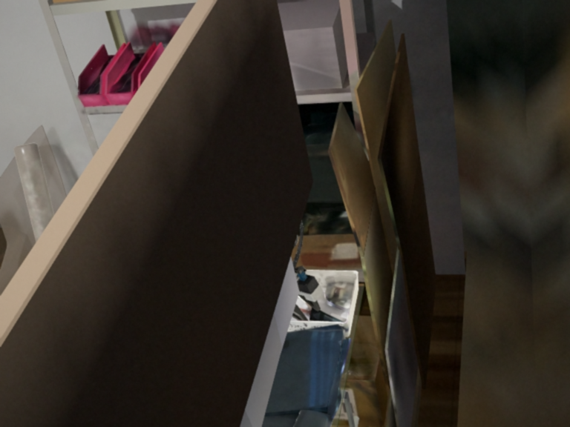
Operator: What is the depth value of the spot at 40,199 in feet? Format: JSON
Robot: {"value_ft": 10.1}
Operator: Estimate the distance from the camera to the spot at 332,308. Measure in feet. Format: JSON
Robot: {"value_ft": 6.0}
Operator: From the viewpoint of this shot, is the spot at 332,419 under 7.9 feet away? Format: JSON
Robot: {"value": true}
Operator: Which object lies further away from the lens, the spot at 288,405 or the spot at 23,159? Format: JSON
Robot: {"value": "spot at 23,159"}
Operator: i need the depth for the spot at 321,384
Measure in feet. Format: JSON
Robot: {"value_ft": 5.4}
Operator: distance the spot at 288,405 and the spot at 357,342
Measure in feet. Format: JSON
Robot: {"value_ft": 4.3}
Operator: How far is the spot at 357,342 from where the picture was taken in feet? Format: JSON
Robot: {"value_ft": 9.5}
